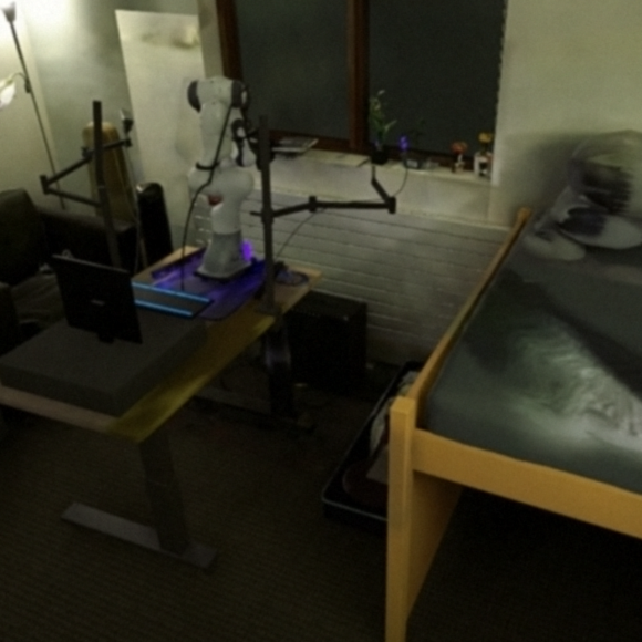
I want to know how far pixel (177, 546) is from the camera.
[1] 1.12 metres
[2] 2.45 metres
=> [2] 2.45 metres
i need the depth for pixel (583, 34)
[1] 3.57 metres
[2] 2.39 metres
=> [2] 2.39 metres
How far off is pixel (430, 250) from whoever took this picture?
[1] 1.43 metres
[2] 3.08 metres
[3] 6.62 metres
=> [2] 3.08 metres
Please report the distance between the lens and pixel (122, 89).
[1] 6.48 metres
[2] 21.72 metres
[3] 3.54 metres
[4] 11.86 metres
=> [3] 3.54 metres
